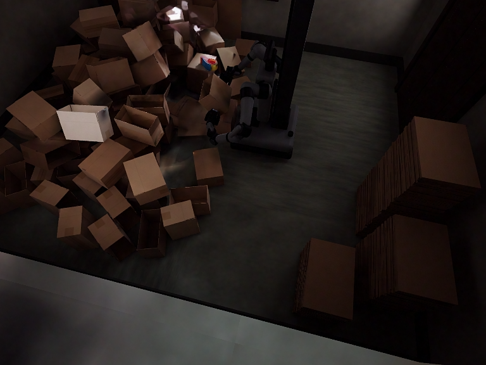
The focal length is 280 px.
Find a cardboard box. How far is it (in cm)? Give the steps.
Location: (86, 123)
Endpoints: (84, 140), (85, 105)
Span in pixels = sqrt((85 - 84)**2 + (140 - 105)**2) = 35 px
Physical span ~ 23.3 cm
Distance = focal length * physical span / span in pixels = 280 * 23.3 / 35 = 186.4 cm
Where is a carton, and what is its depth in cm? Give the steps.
Location: (152, 179)
Endpoints: (137, 157), (153, 200)
Span in pixels = sqrt((153 - 137)**2 + (200 - 157)**2) = 46 px
Physical span ~ 28.6 cm
Distance = focal length * physical span / span in pixels = 280 * 28.6 / 46 = 174.1 cm
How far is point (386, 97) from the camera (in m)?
2.596
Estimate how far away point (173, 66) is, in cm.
248.6
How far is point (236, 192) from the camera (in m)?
2.047
